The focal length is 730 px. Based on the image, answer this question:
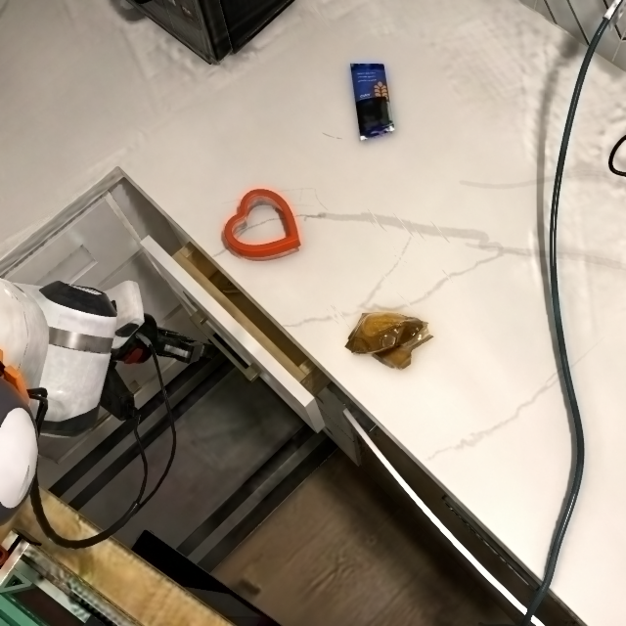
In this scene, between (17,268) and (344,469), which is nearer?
(17,268)

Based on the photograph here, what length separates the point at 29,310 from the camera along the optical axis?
0.646 metres

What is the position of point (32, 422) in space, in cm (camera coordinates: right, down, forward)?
(-20.4, 7.9, 53.2)

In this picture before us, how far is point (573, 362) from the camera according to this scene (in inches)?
36.56

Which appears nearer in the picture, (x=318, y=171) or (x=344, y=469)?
(x=318, y=171)

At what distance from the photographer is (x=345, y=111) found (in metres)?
1.104

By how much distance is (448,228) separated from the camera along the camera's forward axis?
1.015 metres

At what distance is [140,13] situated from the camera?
1.214 metres

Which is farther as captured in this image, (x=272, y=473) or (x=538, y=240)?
(x=272, y=473)

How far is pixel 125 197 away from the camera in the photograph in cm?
122.8

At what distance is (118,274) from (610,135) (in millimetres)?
850

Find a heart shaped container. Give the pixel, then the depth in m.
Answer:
[287,244], 0.985 m

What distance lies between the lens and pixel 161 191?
1.081 meters

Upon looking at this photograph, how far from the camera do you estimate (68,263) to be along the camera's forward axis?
121.8 centimetres

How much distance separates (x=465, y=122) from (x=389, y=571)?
1094 millimetres

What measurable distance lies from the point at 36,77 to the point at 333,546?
1.203 metres

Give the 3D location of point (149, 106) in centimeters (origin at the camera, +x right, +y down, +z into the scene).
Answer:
(-25.6, -32.3, 114.1)

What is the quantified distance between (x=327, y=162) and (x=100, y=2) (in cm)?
51.1
